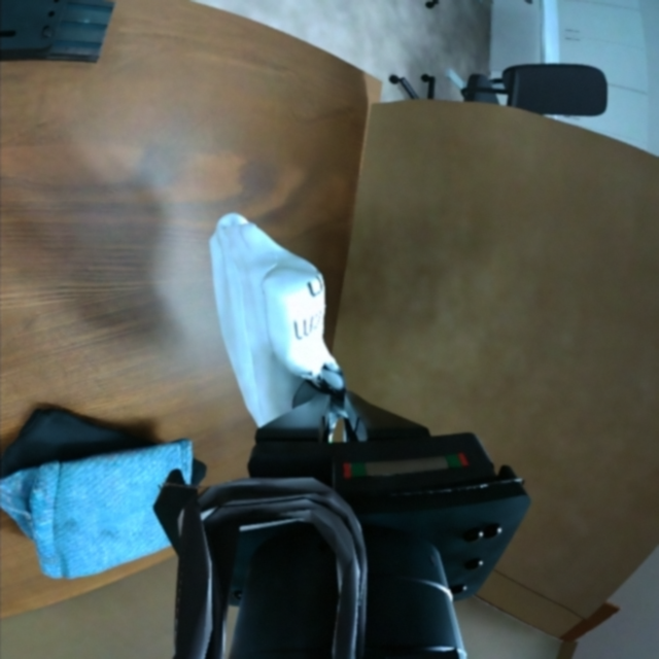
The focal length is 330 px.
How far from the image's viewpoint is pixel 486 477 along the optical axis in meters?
0.075

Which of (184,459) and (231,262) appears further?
(184,459)

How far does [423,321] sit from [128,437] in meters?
0.425

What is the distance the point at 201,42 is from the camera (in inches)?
9.64

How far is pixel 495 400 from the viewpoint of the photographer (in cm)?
41.7

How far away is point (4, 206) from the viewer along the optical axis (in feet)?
0.590

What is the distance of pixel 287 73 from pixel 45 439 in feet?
1.668

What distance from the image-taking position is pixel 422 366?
0.491 meters

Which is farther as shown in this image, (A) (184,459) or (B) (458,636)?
(A) (184,459)

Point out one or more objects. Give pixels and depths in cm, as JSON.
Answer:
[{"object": "white folded shirt", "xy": [295, 371], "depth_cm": 14.9}]

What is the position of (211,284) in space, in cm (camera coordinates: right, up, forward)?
(-14.2, 5.4, 38.4)

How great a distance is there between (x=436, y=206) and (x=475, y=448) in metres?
0.408

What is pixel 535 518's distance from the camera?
0.385 meters

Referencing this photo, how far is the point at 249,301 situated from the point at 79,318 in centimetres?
23.4

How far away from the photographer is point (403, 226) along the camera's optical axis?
1.530 ft

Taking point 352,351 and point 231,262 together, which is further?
point 352,351

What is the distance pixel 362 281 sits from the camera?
53.8 cm

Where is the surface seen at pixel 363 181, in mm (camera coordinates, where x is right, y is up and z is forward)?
(55, 235, 494)
